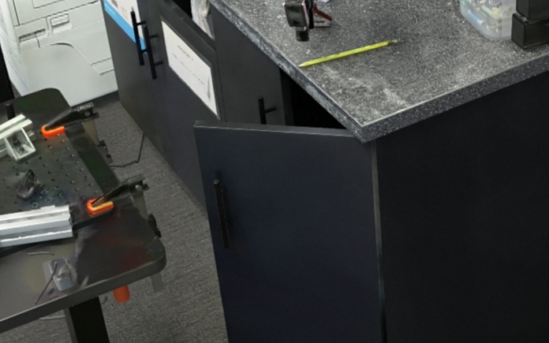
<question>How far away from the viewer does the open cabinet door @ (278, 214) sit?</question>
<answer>around 2.1 m</answer>
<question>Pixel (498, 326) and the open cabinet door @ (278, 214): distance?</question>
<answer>around 0.6 m</answer>
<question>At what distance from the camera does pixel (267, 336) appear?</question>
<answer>around 2.3 m</answer>
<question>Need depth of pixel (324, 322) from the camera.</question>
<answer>around 2.3 m</answer>
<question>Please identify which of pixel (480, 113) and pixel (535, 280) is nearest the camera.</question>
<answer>pixel (480, 113)</answer>
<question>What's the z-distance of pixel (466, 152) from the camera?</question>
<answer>around 2.1 m</answer>
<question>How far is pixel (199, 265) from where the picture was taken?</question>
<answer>around 3.0 m</answer>
